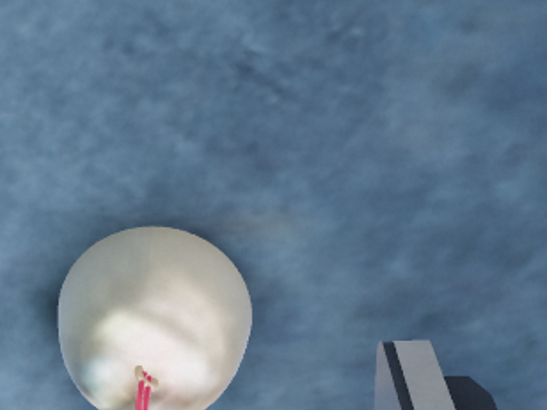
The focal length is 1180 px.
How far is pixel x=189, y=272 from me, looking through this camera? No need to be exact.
around 17 centimetres

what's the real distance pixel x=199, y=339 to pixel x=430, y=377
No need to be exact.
around 4 centimetres

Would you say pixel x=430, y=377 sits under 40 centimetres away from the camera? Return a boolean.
true

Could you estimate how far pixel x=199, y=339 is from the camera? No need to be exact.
around 17 centimetres

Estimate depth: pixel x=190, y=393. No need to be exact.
around 17 centimetres

